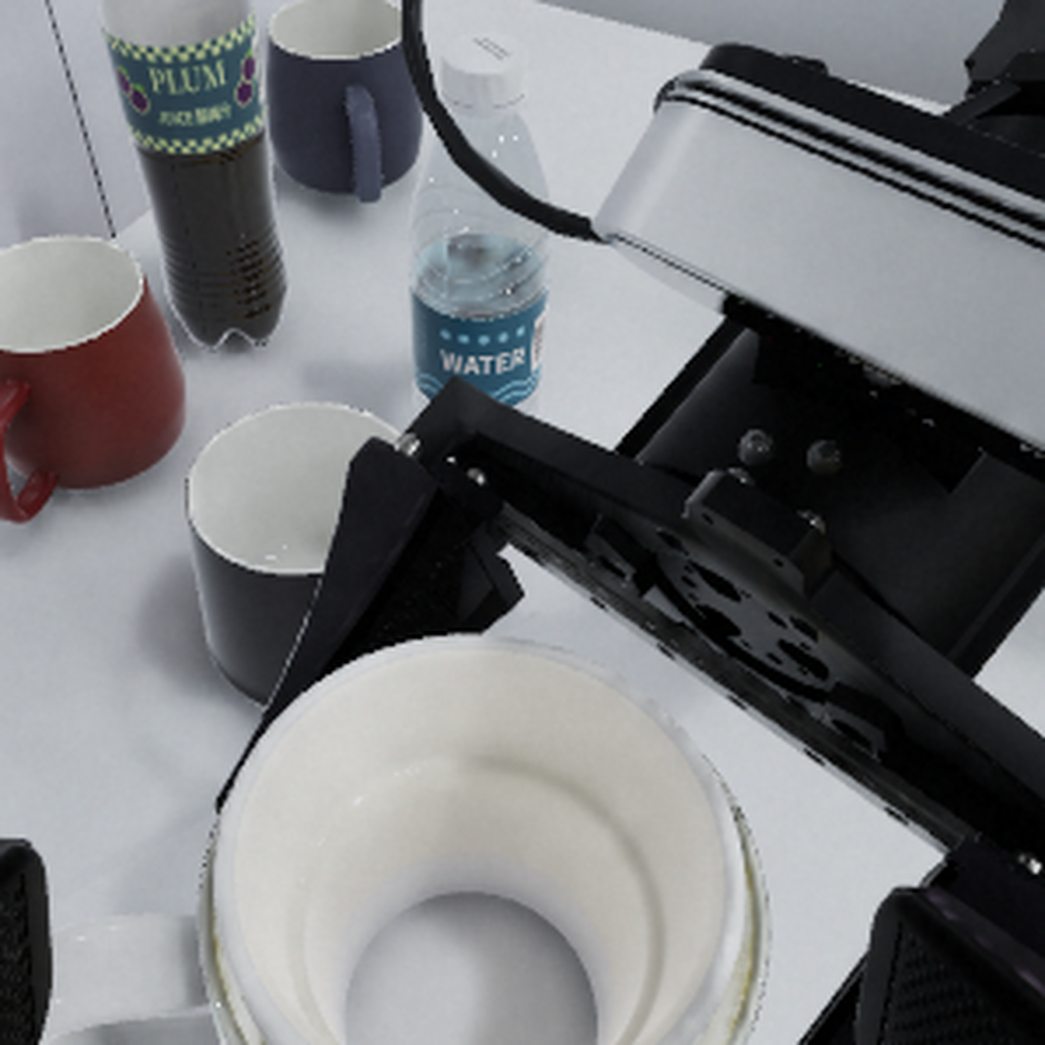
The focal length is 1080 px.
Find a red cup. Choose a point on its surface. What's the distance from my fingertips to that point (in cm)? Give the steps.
Where the fingertips would meet: pixel (451, 940), depth ≈ 11.6 cm
Red cup: pixel (113, 368), depth ≈ 44.6 cm
Ahead = object depth - fingertip depth = 44.6 - 11.6 = 33.0 cm
Right of the fingertips ≈ -13.0 cm
Down from the fingertips ≈ -12.4 cm
Straight-line distance = sqrt(ahead^2 + right^2 + down^2) = sqrt(33.0^2 + (-13.0)^2 + (-12.4)^2) = 37.6 cm
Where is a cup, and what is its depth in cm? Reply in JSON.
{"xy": [588, 854], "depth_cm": 19.0}
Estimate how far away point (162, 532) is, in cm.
48.0
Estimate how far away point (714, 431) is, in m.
0.172
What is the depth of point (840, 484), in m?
0.159
